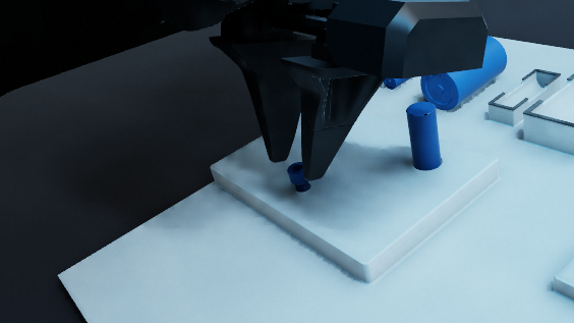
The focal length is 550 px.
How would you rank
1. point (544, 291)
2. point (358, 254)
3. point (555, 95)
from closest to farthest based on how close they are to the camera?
point (544, 291)
point (358, 254)
point (555, 95)

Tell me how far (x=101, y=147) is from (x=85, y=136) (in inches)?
1.49

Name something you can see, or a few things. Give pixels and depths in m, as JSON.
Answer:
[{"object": "short blue cylinder", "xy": [426, 146], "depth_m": 0.301}]

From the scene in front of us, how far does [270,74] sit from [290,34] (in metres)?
0.028

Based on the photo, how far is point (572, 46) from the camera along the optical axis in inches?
17.18

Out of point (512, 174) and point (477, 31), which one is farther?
point (512, 174)

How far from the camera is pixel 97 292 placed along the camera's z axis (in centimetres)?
30.9

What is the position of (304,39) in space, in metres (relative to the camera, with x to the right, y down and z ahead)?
(0.010, -0.071, 0.320)

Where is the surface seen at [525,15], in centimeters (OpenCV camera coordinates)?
(22.3, -13.6, 50.8)

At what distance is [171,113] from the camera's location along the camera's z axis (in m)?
0.508

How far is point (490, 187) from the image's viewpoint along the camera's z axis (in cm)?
30.5

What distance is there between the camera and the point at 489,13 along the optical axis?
53.2 cm

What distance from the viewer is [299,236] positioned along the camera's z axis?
30.4cm

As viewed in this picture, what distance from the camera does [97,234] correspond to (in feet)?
1.216

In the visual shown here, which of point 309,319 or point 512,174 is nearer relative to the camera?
point 309,319

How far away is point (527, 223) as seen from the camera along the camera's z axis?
0.275 metres

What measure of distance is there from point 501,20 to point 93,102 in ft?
1.363

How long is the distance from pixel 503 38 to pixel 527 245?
272 millimetres
